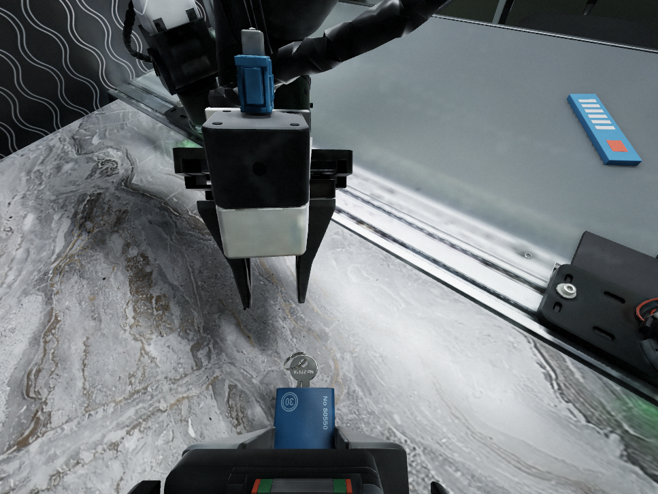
Range to the key at (308, 372)?
around 19 centimetres
Range to the flat blue block at (599, 120)?
around 40 centimetres
Range to the surface at (338, 121)?
around 45 centimetres
Range to the surface at (479, 52)?
around 55 centimetres
Range to the surface at (211, 347)?
around 27 centimetres
Range to the surface at (91, 136)?
around 49 centimetres
